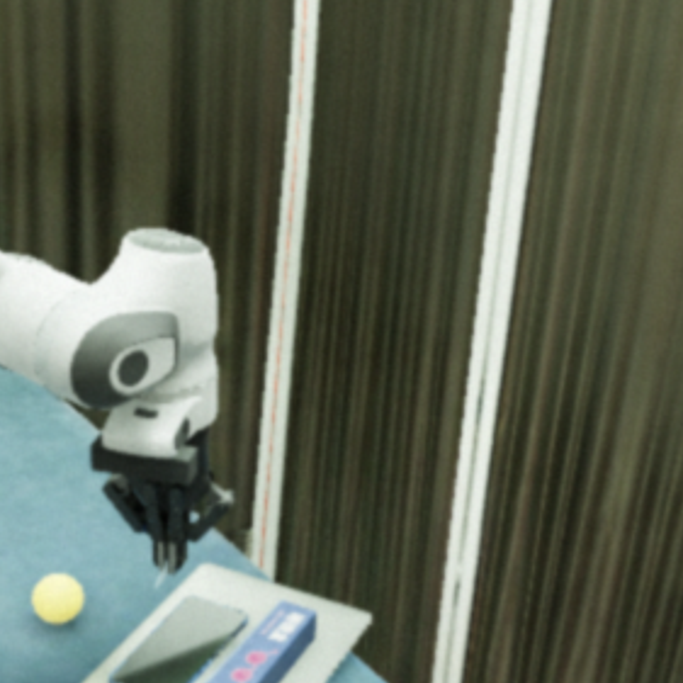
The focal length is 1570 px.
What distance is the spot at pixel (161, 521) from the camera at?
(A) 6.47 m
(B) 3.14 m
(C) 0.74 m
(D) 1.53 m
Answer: D
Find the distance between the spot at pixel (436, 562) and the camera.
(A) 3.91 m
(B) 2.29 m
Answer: B
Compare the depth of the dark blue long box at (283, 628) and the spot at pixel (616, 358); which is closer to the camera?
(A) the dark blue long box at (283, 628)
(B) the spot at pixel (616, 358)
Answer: A
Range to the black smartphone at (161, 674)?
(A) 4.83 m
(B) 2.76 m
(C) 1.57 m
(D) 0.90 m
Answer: C
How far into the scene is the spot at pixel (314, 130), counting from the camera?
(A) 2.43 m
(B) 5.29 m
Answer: A
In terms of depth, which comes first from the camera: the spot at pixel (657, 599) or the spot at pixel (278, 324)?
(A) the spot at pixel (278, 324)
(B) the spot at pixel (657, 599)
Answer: B
